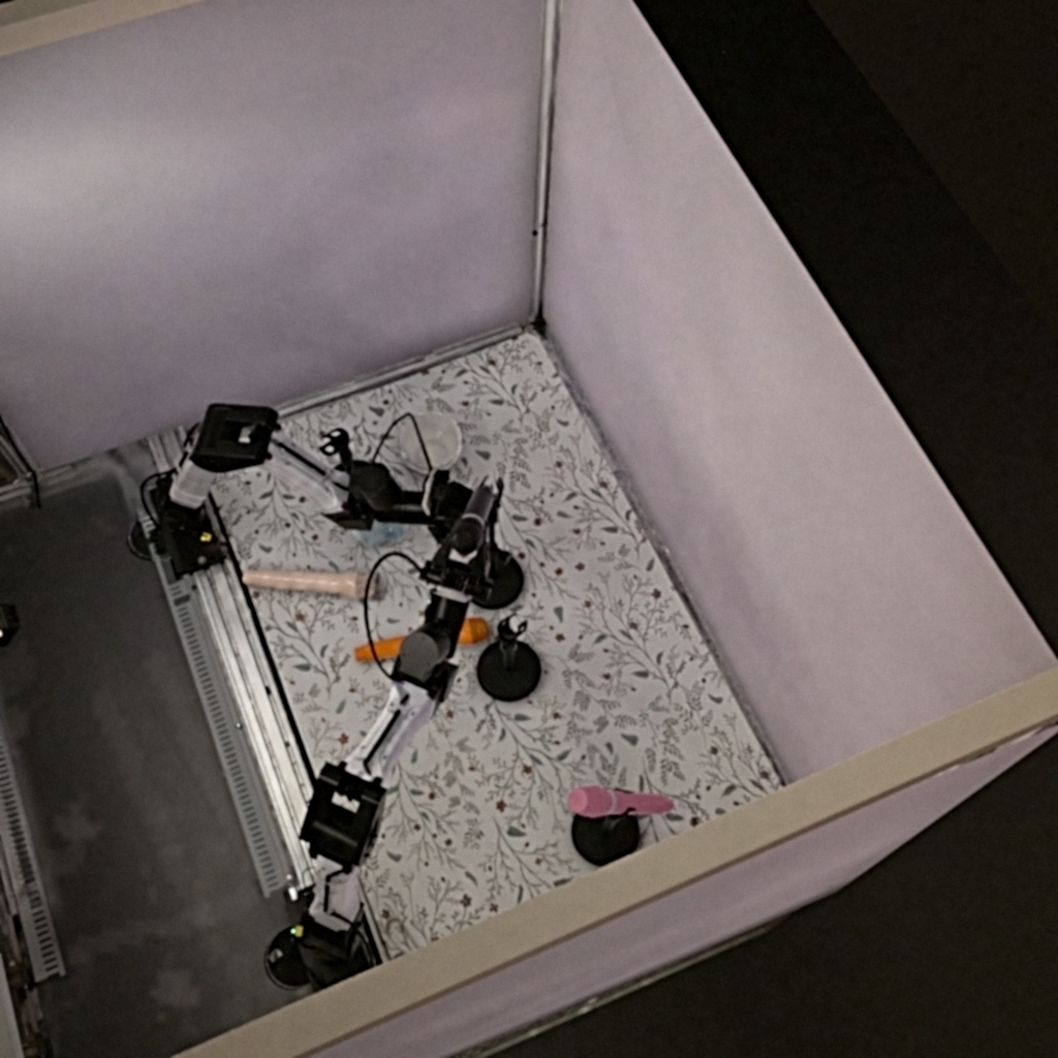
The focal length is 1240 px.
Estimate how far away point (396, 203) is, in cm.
205.9
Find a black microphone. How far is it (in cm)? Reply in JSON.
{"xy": [472, 527], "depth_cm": 168.4}
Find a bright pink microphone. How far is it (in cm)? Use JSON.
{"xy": [593, 800], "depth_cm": 177.7}
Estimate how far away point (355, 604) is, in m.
2.210
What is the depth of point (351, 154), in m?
1.921
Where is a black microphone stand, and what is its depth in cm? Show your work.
Position in the image: (512, 657)
Edge pixels: (476, 669), (534, 651)
Span in the image = √((534 − 476)² + (669 − 651)²) = 61 px
Physical span ≈ 10.7 cm
Distance from the camera = focal length × physical span / span in the image = 1240 × 10.7 / 61 = 217.5 cm
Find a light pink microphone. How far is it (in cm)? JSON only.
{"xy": [258, 577], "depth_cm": 219.5}
